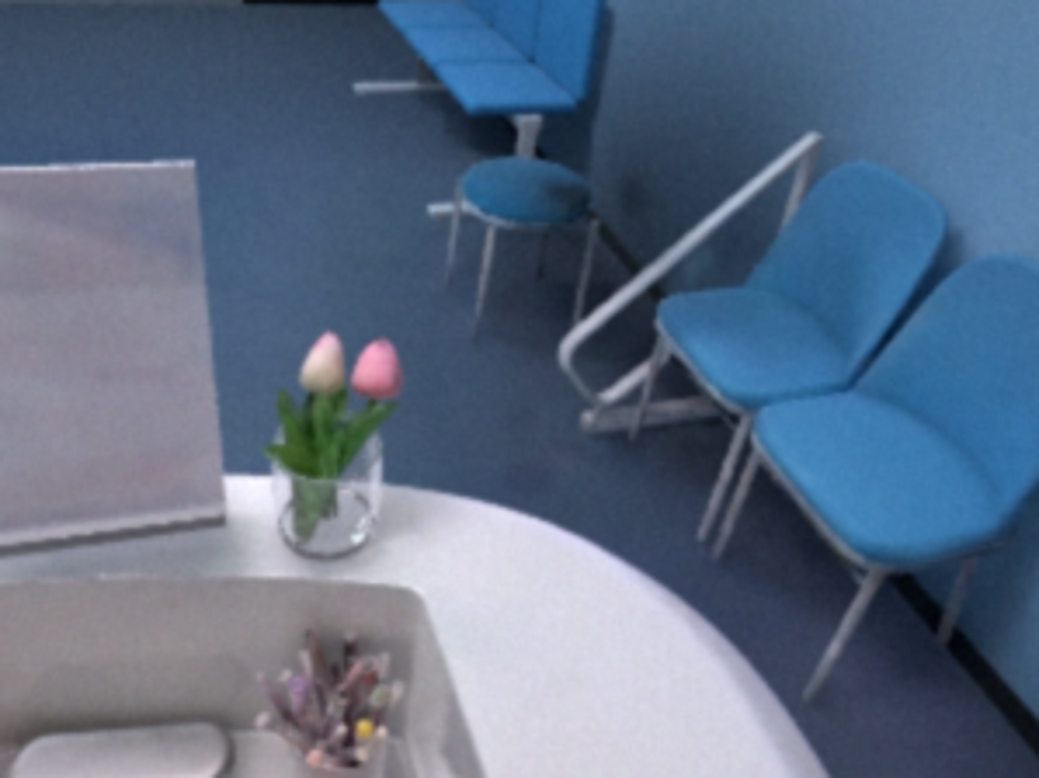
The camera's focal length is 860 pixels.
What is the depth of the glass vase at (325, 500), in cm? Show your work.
Physical size ≈ 7.8 cm
Edge pixels: (274, 509), (382, 492)
Apparent size = √((382 − 274)² + (509 − 492)²) = 109 px
Distance from the camera = focal length × physical size / apparent size = 860 × 7.8 / 109 = 61.5 cm
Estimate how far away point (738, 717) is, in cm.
57.3
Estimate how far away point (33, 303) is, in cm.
53.0
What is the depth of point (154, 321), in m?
0.560
